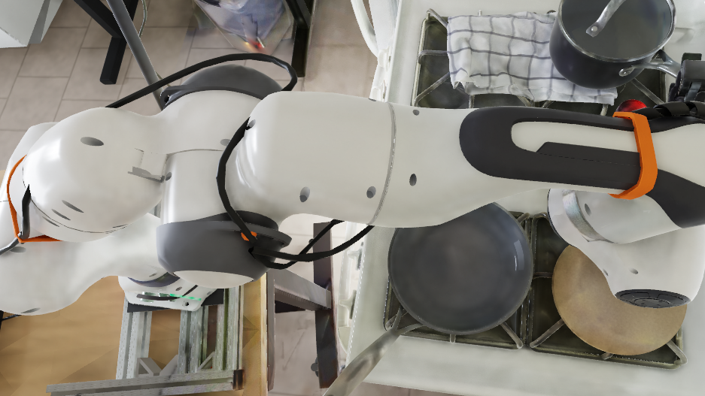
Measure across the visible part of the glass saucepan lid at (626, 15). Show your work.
True size ~ 17.1 cm
Opposite edges: (557, 15), (676, 15)
Size in the image = 676 - 557 = 119 px
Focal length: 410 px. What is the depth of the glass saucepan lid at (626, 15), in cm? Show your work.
Distance = focal length * true size / size in the image = 410 * 17.1 / 119 = 58.9 cm
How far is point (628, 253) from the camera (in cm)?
42.4
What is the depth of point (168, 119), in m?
0.373
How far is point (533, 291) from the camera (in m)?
0.636
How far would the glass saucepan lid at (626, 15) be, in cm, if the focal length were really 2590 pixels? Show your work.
Distance = focal length * true size / size in the image = 2590 * 17.1 / 119 = 372.2 cm
